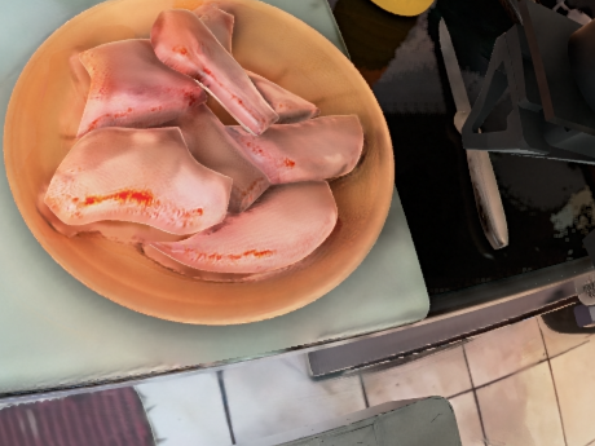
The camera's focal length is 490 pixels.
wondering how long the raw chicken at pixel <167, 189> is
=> 74 millimeters
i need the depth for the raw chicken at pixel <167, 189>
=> 193 millimeters
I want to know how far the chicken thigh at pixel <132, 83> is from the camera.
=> 212 millimeters
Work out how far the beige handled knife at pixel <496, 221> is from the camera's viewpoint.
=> 289 millimeters
